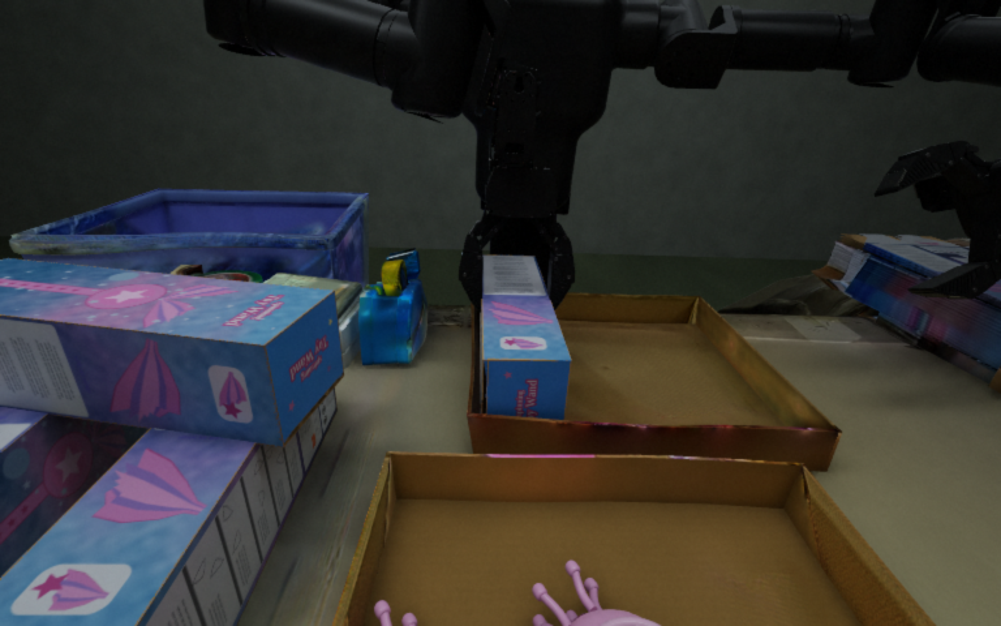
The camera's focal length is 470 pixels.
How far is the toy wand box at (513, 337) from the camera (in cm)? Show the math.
Physical span ≈ 8.7 cm
Edges: (479, 337), (562, 337)
Span in pixels = 562 - 479 = 83 px
Distance from the camera = focal length · physical span / span in pixels = 470 · 8.7 / 83 = 49.3 cm
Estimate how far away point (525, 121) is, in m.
0.482
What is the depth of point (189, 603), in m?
0.270
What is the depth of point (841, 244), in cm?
93.8
